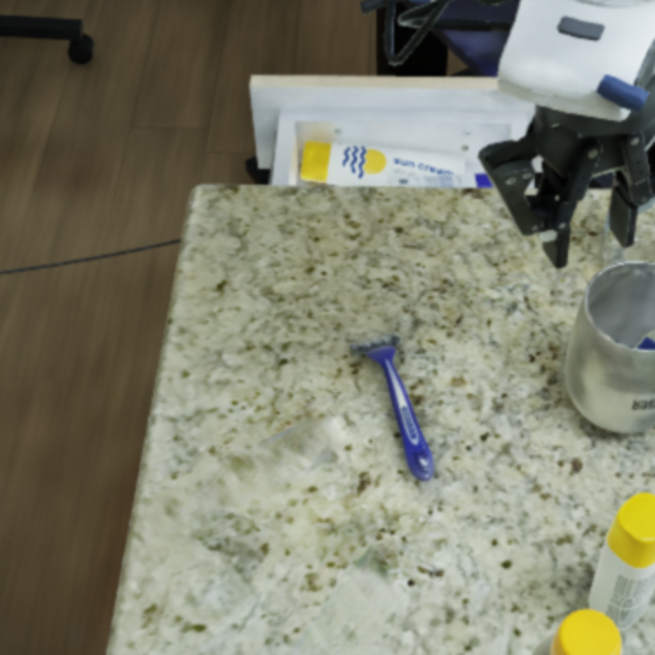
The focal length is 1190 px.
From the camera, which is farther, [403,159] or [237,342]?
[403,159]

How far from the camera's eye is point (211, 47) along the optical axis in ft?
7.98

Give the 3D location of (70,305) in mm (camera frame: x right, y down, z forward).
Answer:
(-434, -37, 2019)

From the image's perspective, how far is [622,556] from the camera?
0.69 meters

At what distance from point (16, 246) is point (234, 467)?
1.37 meters

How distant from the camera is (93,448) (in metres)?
1.84

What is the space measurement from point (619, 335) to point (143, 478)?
360 millimetres

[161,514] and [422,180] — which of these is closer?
[161,514]

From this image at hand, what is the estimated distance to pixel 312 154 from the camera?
116.5 cm

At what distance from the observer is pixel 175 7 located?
8.263ft

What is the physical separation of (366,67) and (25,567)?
1202mm

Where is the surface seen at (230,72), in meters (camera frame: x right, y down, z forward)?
(-0.195, -0.515, 2.382)

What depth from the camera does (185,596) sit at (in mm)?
786

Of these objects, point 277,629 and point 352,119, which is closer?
point 277,629

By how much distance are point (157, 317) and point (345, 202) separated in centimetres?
104.4

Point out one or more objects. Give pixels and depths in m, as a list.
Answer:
- white bottle [626,605]: 0.728 m
- blue razor [410,427]: 0.842 m

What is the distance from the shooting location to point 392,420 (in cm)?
86.4

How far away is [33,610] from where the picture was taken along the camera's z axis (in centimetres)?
168.2
